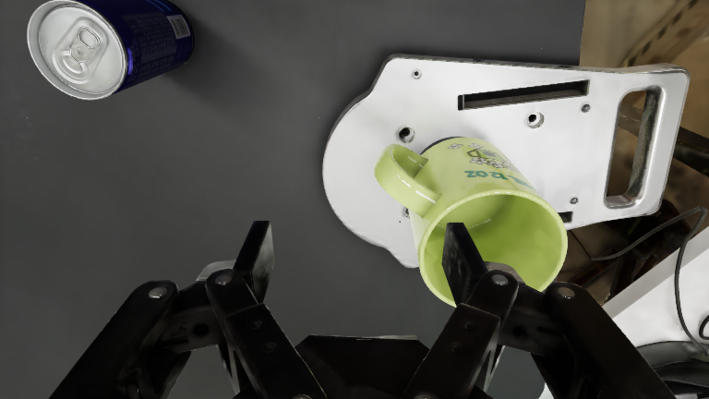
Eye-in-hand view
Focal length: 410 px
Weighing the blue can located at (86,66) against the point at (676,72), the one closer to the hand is the blue can located at (86,66).
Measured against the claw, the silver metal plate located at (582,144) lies right.
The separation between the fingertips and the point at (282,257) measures 240 mm.
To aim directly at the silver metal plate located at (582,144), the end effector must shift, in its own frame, down.
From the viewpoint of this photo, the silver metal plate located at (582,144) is 330 mm away.
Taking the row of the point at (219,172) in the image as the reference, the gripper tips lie below it.
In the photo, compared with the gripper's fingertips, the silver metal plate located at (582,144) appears higher.
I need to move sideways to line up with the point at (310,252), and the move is 45 mm left.
